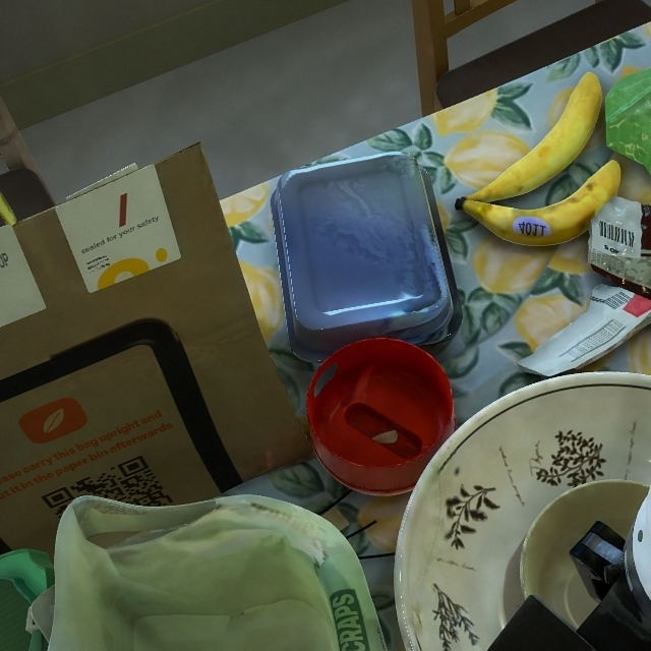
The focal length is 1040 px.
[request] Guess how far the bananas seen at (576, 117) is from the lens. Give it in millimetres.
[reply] About 1019 millimetres
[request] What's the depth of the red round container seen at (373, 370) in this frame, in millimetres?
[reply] About 911 millimetres
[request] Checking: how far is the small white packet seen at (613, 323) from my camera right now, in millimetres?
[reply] About 910 millimetres
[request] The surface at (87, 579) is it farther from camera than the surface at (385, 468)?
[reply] No
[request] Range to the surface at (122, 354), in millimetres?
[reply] About 706 millimetres
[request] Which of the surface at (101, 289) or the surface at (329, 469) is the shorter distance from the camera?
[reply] The surface at (101, 289)
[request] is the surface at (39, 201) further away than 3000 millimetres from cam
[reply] No
